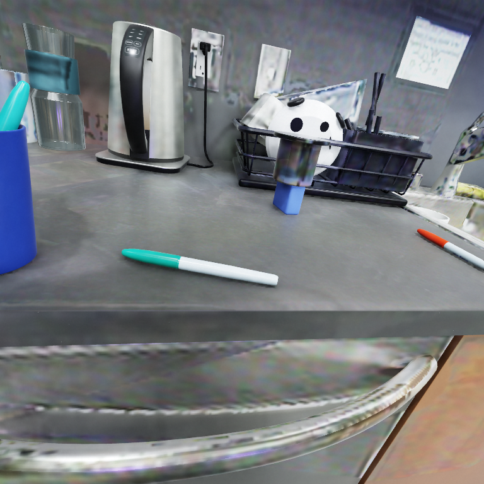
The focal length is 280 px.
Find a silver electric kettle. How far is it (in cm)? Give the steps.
Location: (154, 129)
Opposite edges: (109, 92), (182, 92)
Size in the image = 182 - 109 = 73 px
True size ≈ 13.4 cm
Depth = focal length * true size / size in the image = 280 * 13.4 / 73 = 51.4 cm
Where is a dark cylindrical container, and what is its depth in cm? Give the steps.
Location: (289, 172)
Opposite edges: (288, 214), (302, 134)
Size in the image = sqrt((302 - 288)^2 + (214 - 134)^2) = 81 px
True size ≈ 11.7 cm
Depth = focal length * true size / size in the image = 280 * 11.7 / 81 = 40.4 cm
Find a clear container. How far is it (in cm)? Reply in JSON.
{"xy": [49, 48], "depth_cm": 50.6}
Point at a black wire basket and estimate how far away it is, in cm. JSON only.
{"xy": [384, 167], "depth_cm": 54.6}
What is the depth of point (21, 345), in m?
0.20
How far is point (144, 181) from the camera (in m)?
0.48
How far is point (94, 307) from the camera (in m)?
0.20
